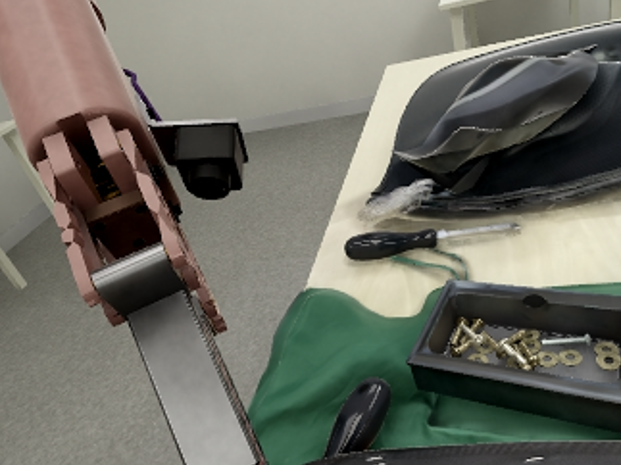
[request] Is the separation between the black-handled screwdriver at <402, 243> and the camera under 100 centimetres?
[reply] Yes.
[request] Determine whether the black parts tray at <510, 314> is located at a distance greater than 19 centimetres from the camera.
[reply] Yes.
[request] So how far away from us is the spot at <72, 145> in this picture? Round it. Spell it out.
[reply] Nineteen centimetres.
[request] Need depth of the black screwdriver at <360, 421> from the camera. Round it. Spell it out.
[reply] Thirty-nine centimetres.
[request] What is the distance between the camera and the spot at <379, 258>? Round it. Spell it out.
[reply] Sixty-one centimetres.
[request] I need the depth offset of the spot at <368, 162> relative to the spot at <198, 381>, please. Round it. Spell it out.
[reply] Sixty-nine centimetres.
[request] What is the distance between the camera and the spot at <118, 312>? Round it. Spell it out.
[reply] Seventeen centimetres.
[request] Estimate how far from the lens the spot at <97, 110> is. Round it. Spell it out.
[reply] Nineteen centimetres.
